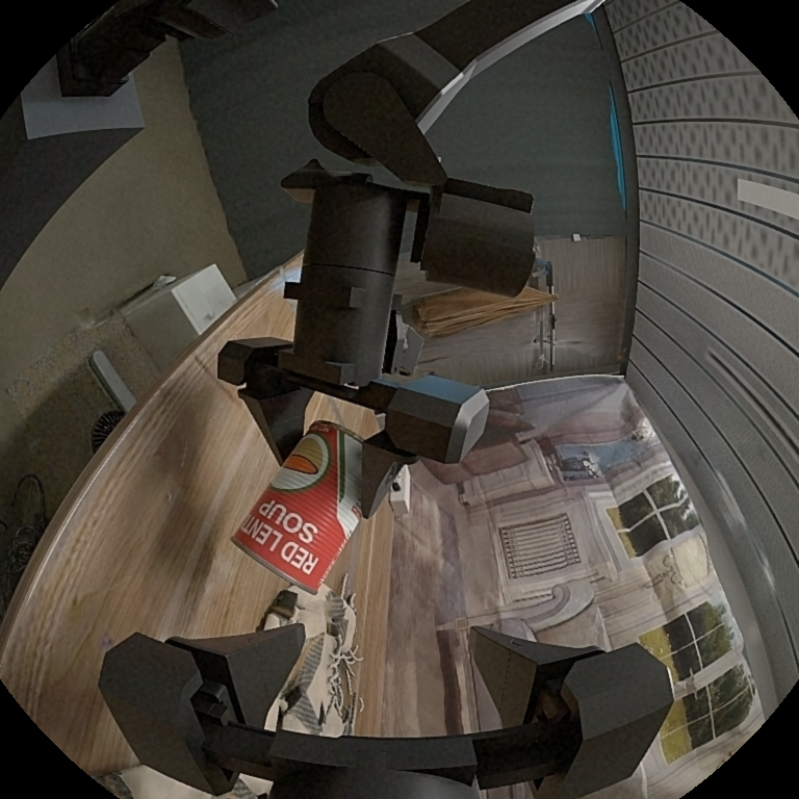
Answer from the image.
Between pixel (350, 493) and pixel (176, 606), the closer to the fingers is pixel (350, 493).
Measured along the approach axis, the fingertips are short of the can by 0.044 meters.
The gap between the jaw tips and pixel (346, 559) is about 0.443 meters.
To be in line with the can, the fingertips should slide 0.047 meters left.
Judging by the wrist camera, the tool tip reaches alignment with the can by moving up.
